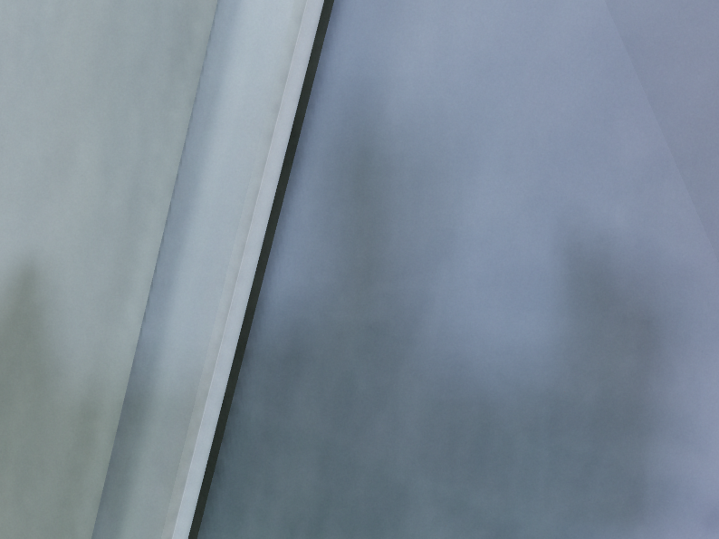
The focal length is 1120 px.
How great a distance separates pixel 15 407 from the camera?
0.188 m

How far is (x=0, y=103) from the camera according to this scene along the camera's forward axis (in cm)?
17.0

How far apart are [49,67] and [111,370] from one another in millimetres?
57

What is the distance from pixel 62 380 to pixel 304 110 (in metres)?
0.105

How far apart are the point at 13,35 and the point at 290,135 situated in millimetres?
111

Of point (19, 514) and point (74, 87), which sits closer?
point (74, 87)

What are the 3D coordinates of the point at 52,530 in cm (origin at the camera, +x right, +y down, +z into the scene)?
(-5.5, 4.7, 20.2)

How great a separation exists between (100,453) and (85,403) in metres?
0.012

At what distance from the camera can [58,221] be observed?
182mm

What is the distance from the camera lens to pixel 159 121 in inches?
7.42

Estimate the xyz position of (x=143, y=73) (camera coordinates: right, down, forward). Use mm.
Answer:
(-36, -32, 183)

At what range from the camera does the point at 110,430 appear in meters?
0.205

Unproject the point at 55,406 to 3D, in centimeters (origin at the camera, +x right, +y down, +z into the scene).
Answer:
(-5.3, 2.4, 19.4)

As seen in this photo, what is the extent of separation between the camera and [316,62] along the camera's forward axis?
269mm

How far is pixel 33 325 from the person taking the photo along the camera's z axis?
7.30 inches

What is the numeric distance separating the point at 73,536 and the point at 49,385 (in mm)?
33

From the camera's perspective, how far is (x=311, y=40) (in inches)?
10.08

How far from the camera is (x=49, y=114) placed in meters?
0.175

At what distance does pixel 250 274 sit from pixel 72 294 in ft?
0.233

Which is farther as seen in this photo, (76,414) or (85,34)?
(76,414)
